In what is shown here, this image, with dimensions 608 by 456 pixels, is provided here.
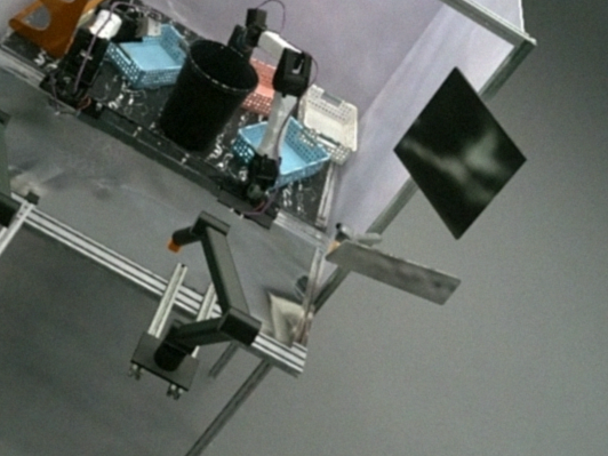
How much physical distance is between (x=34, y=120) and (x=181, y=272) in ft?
2.029

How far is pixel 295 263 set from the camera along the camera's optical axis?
103.92 inches

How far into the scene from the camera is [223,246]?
1915 mm

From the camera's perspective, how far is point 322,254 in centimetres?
274.8

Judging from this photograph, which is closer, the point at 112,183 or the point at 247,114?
the point at 112,183

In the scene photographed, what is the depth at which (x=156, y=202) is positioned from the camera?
8.213 ft

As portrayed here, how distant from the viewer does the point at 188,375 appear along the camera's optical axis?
6.814 ft

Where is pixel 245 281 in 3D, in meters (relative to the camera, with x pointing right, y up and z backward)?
(-0.162, -0.148, -2.468)

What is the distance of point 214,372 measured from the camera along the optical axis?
3.193m

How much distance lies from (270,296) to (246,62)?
2.482 feet

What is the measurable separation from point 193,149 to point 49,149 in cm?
48.6

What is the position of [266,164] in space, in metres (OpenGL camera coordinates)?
(-0.110, 0.189, -2.654)

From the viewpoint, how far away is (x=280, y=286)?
2.533m

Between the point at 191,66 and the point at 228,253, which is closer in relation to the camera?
the point at 228,253

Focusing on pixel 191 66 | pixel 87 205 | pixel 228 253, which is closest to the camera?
pixel 228 253

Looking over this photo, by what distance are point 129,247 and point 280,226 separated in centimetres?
55.7

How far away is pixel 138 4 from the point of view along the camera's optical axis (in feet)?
10.562
